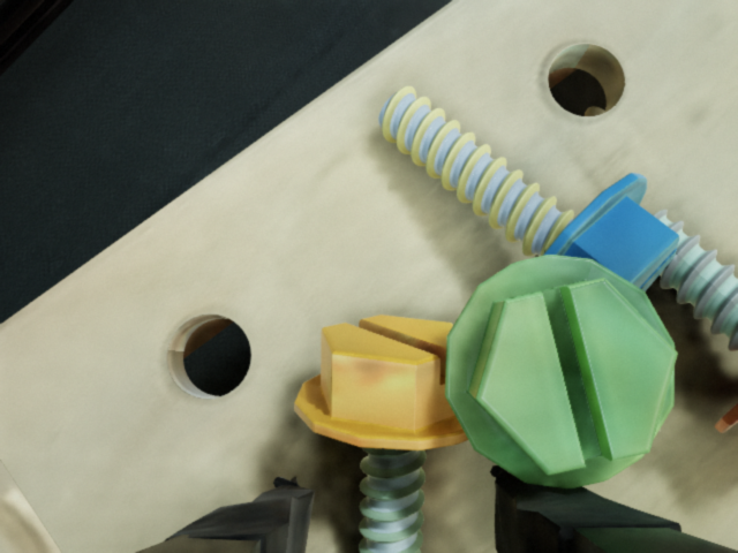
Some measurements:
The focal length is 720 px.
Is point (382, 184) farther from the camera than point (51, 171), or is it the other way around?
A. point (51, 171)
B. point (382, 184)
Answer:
A. point (51, 171)
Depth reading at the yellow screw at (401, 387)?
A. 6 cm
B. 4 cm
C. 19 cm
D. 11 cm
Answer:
D. 11 cm
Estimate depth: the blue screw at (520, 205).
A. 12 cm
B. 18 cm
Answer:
A. 12 cm
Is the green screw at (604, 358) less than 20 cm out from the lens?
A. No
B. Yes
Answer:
B. Yes
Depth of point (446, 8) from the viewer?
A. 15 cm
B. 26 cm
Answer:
A. 15 cm
